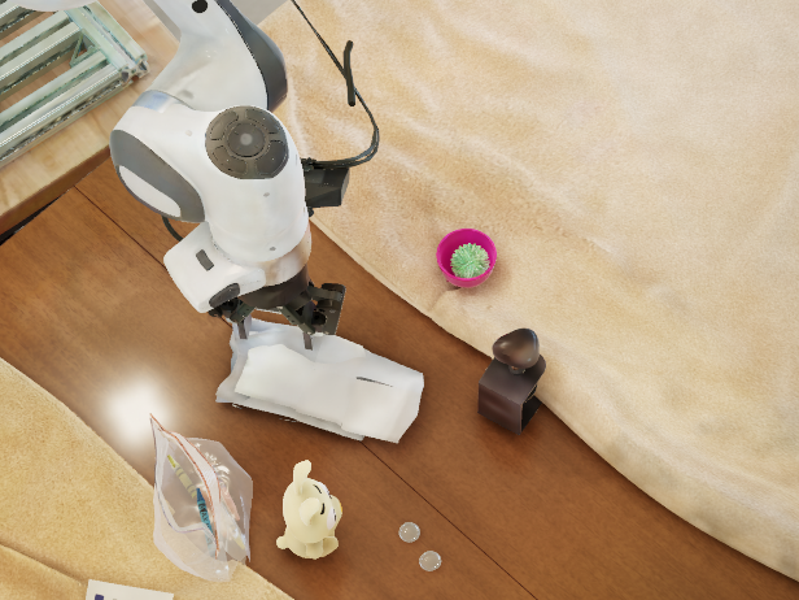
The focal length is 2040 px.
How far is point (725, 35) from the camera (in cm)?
217.9
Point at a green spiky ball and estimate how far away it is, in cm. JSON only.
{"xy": [475, 261], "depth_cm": 202.2}
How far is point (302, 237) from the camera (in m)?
1.796
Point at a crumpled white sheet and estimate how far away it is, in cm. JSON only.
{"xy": [278, 383], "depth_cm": 197.8}
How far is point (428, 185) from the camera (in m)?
2.102
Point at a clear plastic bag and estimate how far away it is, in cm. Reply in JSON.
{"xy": [175, 520], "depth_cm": 193.4}
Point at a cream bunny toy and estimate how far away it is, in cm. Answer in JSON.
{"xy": [310, 530], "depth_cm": 183.8}
